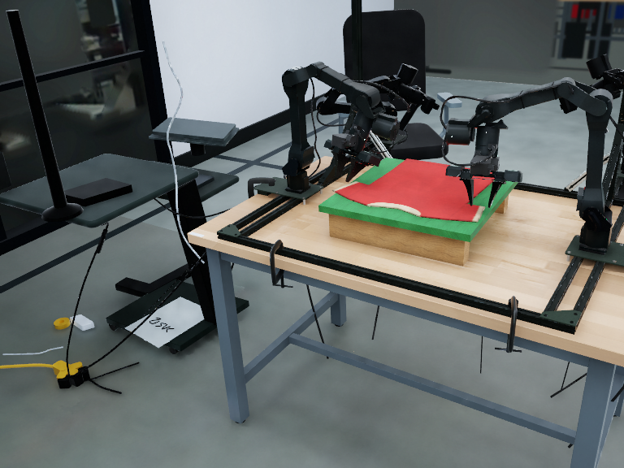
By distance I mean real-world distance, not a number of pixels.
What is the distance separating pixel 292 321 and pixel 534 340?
1.515 metres

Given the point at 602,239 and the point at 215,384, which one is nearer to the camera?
the point at 602,239

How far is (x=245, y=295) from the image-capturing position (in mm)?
2967

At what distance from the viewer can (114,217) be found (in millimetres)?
2121

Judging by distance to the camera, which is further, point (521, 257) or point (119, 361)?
point (119, 361)

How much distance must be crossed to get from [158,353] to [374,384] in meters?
0.913

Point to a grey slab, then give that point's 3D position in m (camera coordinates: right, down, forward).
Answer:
[201,132], at (-0.448, -0.412, 2.533)

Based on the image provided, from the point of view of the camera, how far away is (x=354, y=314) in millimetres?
2776

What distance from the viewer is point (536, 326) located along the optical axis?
1353 millimetres

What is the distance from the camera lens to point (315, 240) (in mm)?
1778

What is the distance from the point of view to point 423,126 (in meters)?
3.533

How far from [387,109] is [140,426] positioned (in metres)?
1.501

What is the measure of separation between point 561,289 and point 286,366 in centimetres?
129.1

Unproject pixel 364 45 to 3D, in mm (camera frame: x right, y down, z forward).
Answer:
(288, -1039, 3421)

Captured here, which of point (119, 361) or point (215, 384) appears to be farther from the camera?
point (119, 361)

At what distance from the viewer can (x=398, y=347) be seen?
2.541 metres

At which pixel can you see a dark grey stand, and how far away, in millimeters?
(102, 199), 2207 millimeters

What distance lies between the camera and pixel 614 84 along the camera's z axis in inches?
78.08

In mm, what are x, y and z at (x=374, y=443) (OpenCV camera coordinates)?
(208, 699, 2076)

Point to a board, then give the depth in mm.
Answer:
[443,233], 1572 mm
